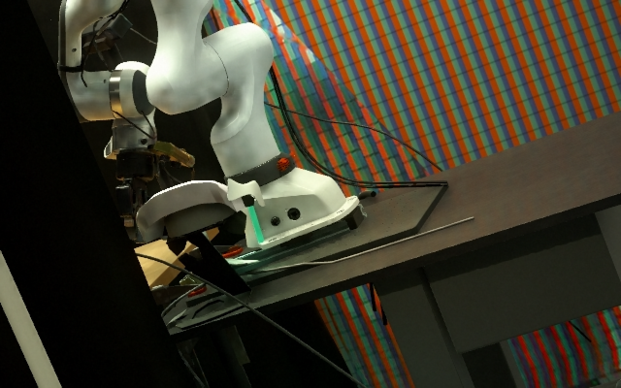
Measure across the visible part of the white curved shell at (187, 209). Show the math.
Real span ≈ 22.9 cm
Edges: (136, 214), (264, 203)
Span in the image = √((264 − 136)² + (214 − 203)²) = 128 px
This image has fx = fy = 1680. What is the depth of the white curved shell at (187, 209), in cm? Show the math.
Distance = focal length × real span / span in the image = 1680 × 22.9 / 128 = 300.6 cm
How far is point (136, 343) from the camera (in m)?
2.484
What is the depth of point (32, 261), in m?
2.462
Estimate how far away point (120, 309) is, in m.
2.475
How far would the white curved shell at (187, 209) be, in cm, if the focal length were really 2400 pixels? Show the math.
Distance = focal length × real span / span in the image = 2400 × 22.9 / 128 = 429.4 cm
